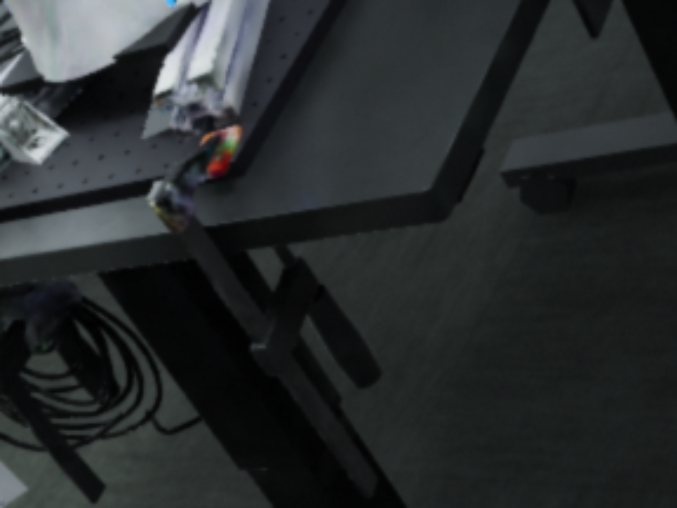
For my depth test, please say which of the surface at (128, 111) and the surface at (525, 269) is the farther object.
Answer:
The surface at (525, 269)
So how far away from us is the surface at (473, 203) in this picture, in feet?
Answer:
7.6 feet
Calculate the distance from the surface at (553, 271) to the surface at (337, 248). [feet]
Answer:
1.4 feet
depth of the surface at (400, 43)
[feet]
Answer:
3.4 feet
